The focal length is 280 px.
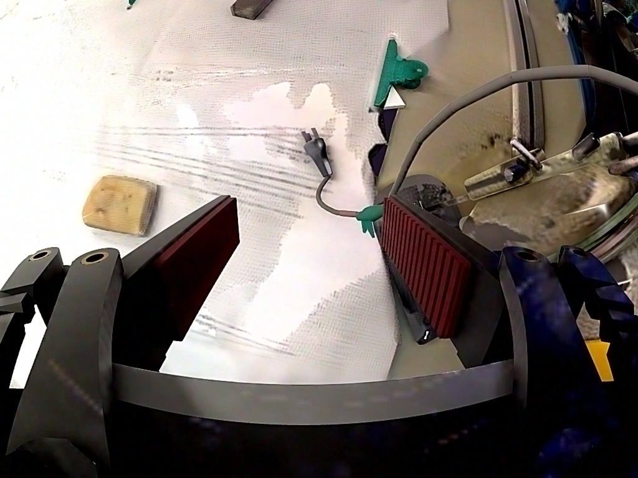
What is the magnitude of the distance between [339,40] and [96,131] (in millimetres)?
424

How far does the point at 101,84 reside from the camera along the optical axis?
13.81 inches

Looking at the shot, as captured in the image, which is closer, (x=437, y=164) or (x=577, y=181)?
(x=577, y=181)

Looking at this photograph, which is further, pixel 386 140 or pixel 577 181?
pixel 386 140

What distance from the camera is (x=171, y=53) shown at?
35.8 centimetres

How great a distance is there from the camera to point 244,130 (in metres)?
0.355

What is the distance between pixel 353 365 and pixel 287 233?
0.634 ft

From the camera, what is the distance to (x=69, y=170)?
1.121ft

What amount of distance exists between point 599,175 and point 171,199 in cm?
42.4

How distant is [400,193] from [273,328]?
0.774ft

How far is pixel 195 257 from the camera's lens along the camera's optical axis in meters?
0.073

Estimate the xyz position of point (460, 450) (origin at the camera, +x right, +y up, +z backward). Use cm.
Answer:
(1.2, -1.8, -1.7)

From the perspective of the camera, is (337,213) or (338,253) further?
(338,253)

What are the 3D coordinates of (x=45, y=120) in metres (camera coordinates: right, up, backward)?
(-0.549, 0.238, -0.343)

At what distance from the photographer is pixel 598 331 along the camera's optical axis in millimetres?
78

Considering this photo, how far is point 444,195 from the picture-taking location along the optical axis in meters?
0.354

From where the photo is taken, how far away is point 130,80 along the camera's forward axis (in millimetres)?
353
